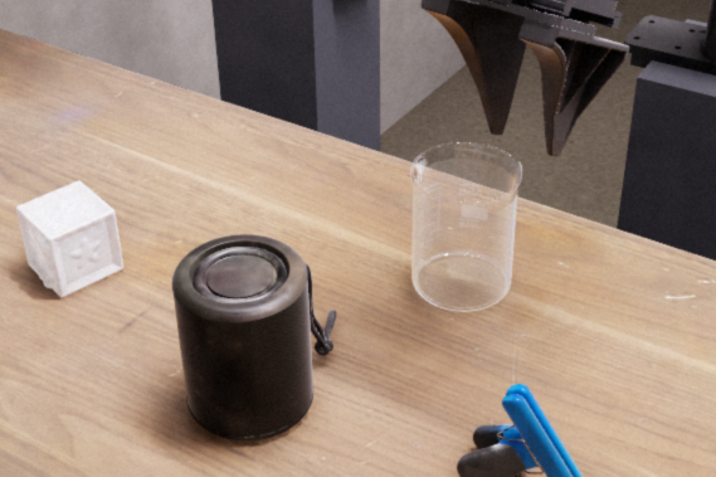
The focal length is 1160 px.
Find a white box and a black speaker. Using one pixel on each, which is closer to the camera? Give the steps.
White box: pixel (74, 258), depth: about 82.0 cm
Black speaker: pixel (229, 281), depth: about 67.7 cm
Depths: 67.7 < 82.0
Answer: black speaker
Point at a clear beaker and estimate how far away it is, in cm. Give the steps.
Position in the image: (467, 263)
Edges: (466, 142), (466, 310)
Apparent size = 310 - 142 = 168 px
True size: about 11.6 cm
Depth = focal length * true size / apparent size = 1160 * 11.6 / 168 = 80.1 cm
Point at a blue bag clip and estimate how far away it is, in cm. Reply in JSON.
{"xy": [548, 451], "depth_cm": 64.0}
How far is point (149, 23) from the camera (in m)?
1.892
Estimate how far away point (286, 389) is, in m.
0.690
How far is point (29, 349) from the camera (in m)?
0.782
